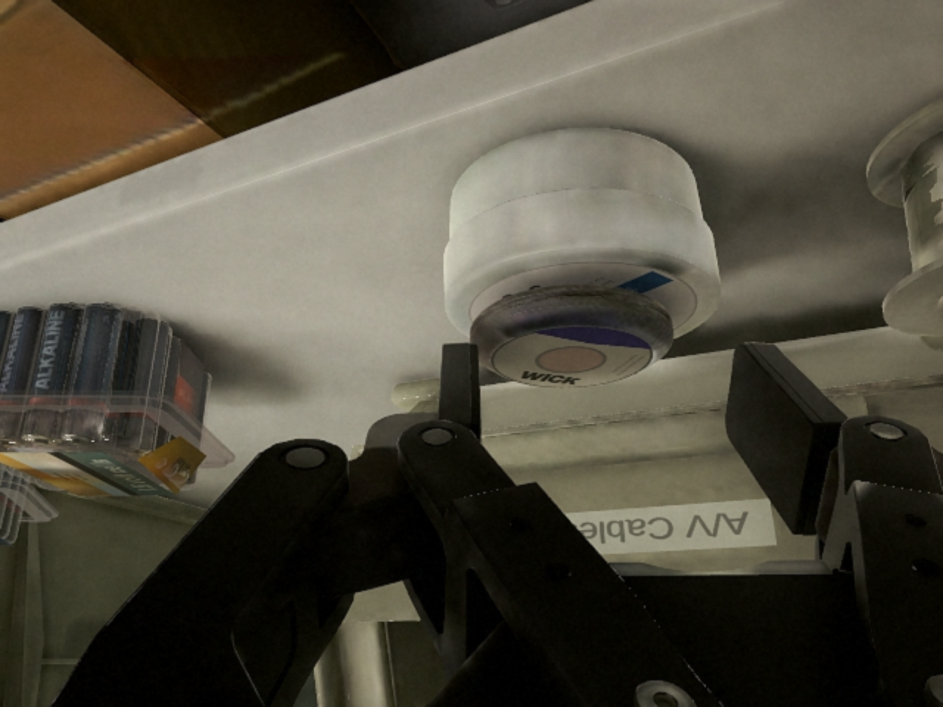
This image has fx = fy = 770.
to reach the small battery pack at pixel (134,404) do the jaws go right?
No

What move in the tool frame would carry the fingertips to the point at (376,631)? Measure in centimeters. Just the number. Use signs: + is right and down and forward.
-5.5, 9.6, 2.8

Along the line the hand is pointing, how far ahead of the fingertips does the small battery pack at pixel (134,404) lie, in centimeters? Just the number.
4.3

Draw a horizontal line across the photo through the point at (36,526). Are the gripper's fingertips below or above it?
Above

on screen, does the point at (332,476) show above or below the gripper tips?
Below

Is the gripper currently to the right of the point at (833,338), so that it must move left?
No

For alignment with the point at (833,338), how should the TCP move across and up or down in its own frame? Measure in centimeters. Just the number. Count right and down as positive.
8.6, 2.1

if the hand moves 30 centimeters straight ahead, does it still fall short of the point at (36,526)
No

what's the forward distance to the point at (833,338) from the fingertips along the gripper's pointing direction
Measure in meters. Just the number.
0.073

